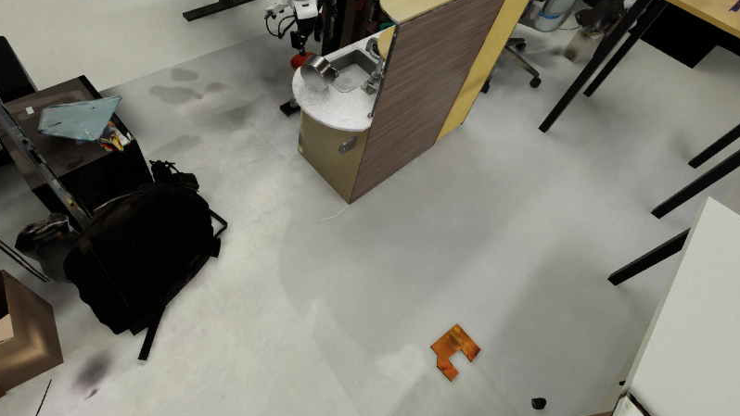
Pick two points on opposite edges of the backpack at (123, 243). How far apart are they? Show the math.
True size ≈ 43.4 cm
Endpoints: (89, 220), (185, 286)
Size in pixels = √((185 − 89)² + (286 − 220)²) = 116 px
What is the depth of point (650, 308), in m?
1.767
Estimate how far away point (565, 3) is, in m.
2.122
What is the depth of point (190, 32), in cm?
250.2
